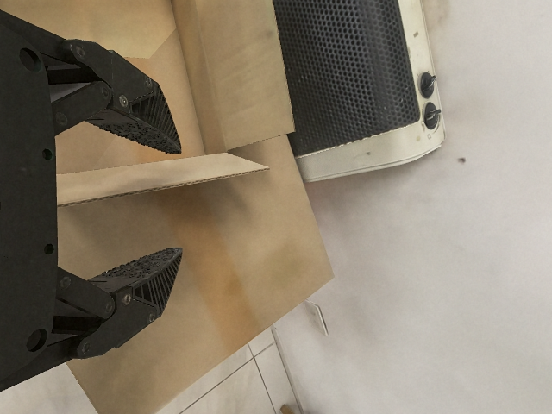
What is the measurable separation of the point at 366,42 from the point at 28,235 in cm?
39.9

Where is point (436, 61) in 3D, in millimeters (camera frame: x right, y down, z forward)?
(225, -204, 382)

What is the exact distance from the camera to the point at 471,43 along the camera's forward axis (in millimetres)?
345

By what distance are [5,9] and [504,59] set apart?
555 mm

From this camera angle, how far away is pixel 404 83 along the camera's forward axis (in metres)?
0.358

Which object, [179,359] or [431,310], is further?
[431,310]

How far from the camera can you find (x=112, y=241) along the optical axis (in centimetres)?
33.5

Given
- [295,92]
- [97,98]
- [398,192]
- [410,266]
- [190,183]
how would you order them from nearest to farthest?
[97,98]
[190,183]
[295,92]
[398,192]
[410,266]

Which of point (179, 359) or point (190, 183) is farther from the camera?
point (179, 359)

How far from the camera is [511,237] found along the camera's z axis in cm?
38.9

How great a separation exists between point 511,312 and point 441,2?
46.5 centimetres

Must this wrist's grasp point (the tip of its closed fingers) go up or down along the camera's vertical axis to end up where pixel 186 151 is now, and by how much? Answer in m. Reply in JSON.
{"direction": "up", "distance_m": 0.073}

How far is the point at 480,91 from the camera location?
0.355m

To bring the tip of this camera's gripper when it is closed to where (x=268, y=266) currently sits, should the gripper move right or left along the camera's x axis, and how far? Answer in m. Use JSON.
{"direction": "right", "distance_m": 0.059}

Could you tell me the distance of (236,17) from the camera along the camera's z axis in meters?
0.275

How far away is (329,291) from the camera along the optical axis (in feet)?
2.727

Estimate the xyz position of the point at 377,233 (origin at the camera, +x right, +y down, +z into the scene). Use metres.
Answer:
(0.219, 0.057, 0.588)

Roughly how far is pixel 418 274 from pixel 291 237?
279 millimetres

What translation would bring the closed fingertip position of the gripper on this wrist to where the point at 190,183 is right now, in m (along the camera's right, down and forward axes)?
(0.004, -0.014, 0.009)

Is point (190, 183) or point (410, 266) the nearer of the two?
point (190, 183)

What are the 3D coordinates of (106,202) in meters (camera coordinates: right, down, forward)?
(-0.206, -0.006, 0.332)

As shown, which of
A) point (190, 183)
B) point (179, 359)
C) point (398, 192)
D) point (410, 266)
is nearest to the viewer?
point (190, 183)

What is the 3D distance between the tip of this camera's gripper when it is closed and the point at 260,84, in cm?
15.0

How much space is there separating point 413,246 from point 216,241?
0.376 m

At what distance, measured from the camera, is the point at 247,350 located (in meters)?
1.280

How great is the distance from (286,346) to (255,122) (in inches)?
49.21

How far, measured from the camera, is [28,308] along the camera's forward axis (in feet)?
0.216
